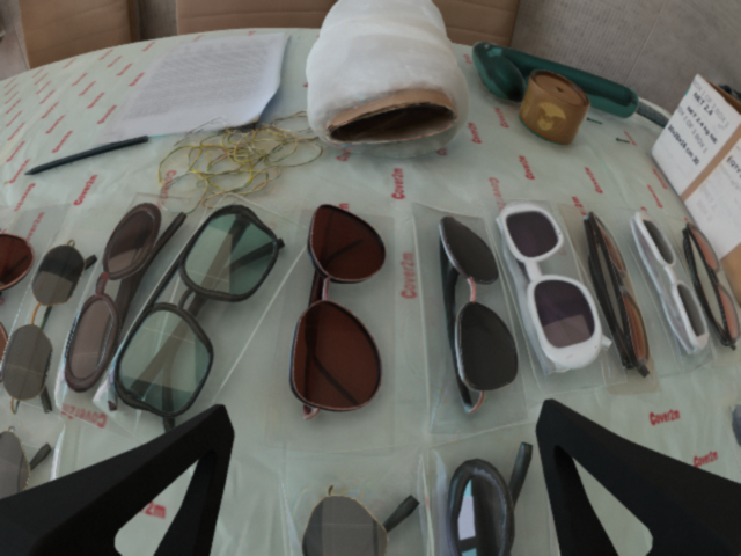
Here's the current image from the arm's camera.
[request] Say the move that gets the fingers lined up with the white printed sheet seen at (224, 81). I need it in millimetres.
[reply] left by 198 mm, then up by 154 mm
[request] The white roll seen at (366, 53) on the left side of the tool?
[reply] yes
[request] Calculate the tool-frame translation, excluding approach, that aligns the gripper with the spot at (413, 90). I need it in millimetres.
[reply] right by 23 mm, then up by 115 mm
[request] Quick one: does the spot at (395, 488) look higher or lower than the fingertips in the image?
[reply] lower
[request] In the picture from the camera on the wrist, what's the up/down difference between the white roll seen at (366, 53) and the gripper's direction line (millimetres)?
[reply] up by 151 mm
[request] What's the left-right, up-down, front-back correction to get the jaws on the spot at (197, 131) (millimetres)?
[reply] left by 188 mm, then up by 91 mm, then forward by 269 mm
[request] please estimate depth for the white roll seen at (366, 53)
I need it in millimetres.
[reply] approximately 276 mm
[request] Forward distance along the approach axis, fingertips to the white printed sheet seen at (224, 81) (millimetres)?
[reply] approximately 366 mm
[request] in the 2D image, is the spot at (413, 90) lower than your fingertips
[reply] no
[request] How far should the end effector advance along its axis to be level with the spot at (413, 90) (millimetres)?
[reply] approximately 230 mm
